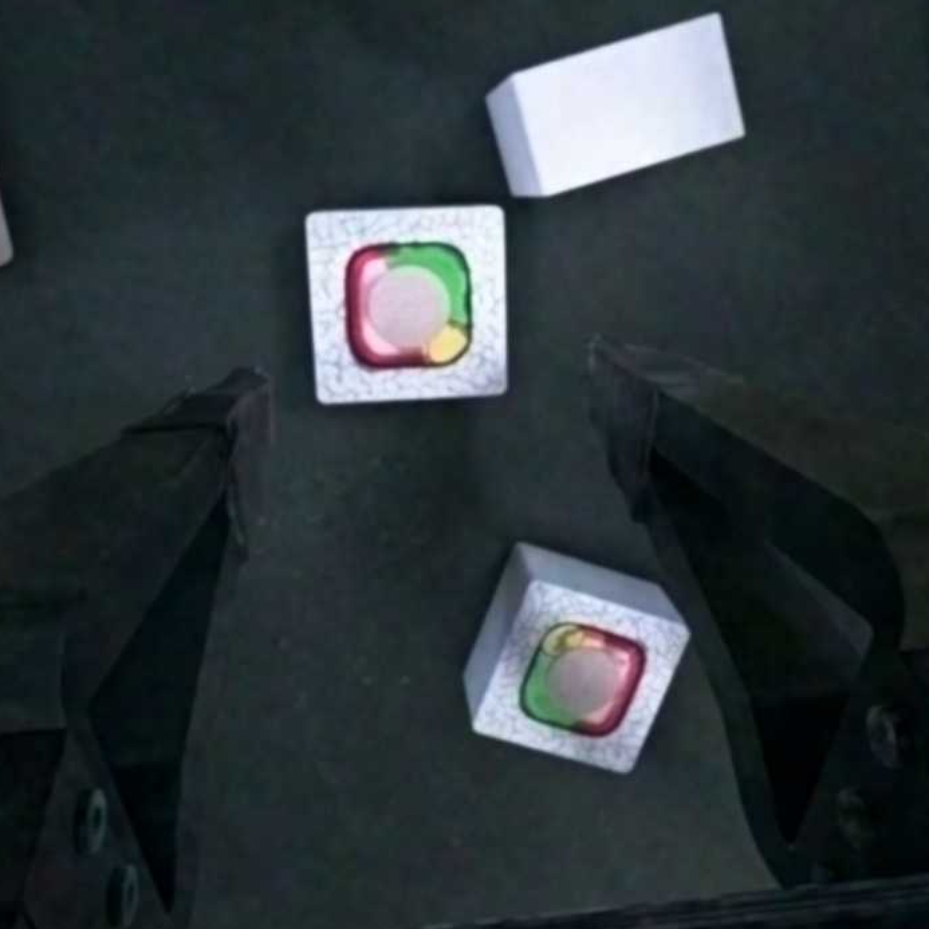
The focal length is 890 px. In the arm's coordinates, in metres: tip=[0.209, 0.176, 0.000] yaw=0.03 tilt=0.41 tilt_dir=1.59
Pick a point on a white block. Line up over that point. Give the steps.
White block: at (404, 317)
Going straight down, the gripper lands at: (419, 337)
Offset right in the image ~ -0.003 m
Offset up in the image ~ 0.004 m
Image right, in the arm's axes = (cos(yaw), sin(yaw)) = (cos(0.03), sin(0.03)) = (1.000, 0.030)
Image up, in the arm's axes = (-sin(yaw), cos(yaw)) = (-0.030, 1.000)
Move = offset right * image right + offset up * image up = -0.003 * (1.000, 0.030) + 0.004 * (-0.030, 1.000) = (-0.003, 0.004) m
New position = tip + move = (0.209, 0.176) + (-0.003, 0.004) = (0.206, 0.180) m
Length of the move = sqrt((-0.003)**2 + 0.004**2) = 0.005 m
Lined up before moving (within 0.02 m)? 0.005 < 0.02, so yes
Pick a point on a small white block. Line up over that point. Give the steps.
Small white block: at (683, 83)
Going straight down, the gripper lands at: (419, 337)
Offset right in the image ~ 0.046 m
Offset up in the image ~ 0.043 m
Image right, in the arm's axes = (cos(yaw), sin(yaw)) = (cos(0.03), sin(0.03)) = (1.000, 0.030)
Image up, in the arm's axes = (-sin(yaw), cos(yaw)) = (-0.030, 1.000)
Move = offset right * image right + offset up * image up = 0.046 * (1.000, 0.030) + 0.043 * (-0.030, 1.000) = (0.045, 0.044) m
New position = tip + move = (0.209, 0.176) + (0.045, 0.044) = (0.254, 0.220) m
Length of the move = sqrt(0.045**2 + 0.044**2) = 0.063 m
Lined up before moving (within 0.02 m)? 0.063 >= 0.02, so no
